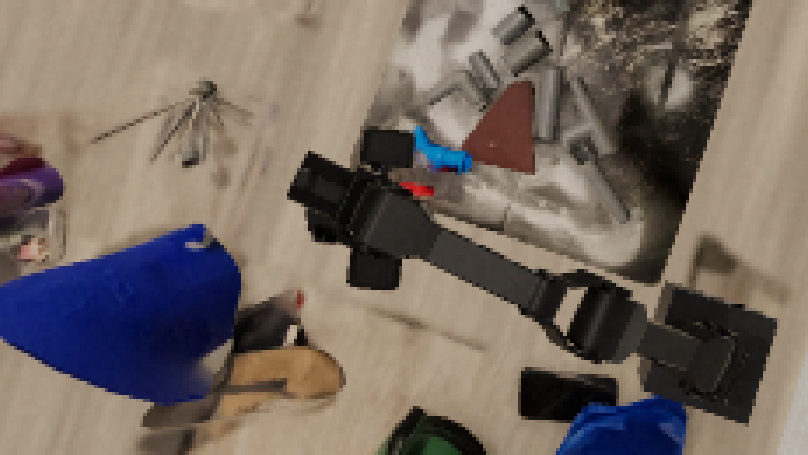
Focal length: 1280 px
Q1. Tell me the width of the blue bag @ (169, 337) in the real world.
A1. 0.22 m

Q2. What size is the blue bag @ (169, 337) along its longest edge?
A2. 0.33 m

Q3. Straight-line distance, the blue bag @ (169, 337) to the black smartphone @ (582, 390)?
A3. 0.61 m

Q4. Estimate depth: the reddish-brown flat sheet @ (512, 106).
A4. 1.70 m

